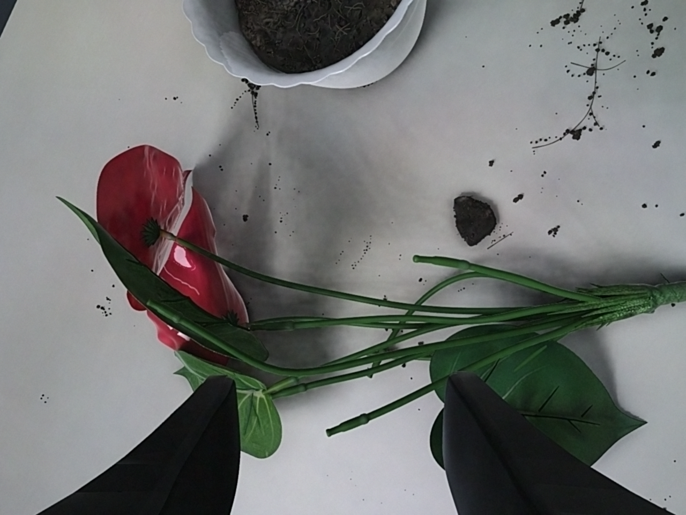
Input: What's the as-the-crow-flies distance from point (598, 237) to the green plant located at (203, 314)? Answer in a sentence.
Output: Going straight from point (598, 237) to the green plant located at (203, 314) covers 8 inches.
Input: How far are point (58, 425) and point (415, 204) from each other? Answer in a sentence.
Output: In the real scene, point (58, 425) and point (415, 204) are separated by 12 inches, point to point.
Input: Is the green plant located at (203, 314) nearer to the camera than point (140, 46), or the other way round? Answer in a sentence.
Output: In the comparison between point (140, 46) and the green plant located at (203, 314), the closer to the camera is the green plant located at (203, 314).
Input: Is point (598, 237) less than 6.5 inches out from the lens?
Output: No.
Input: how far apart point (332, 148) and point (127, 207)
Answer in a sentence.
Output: The segment joining point (332, 148) and point (127, 207) has a length of 5 inches.
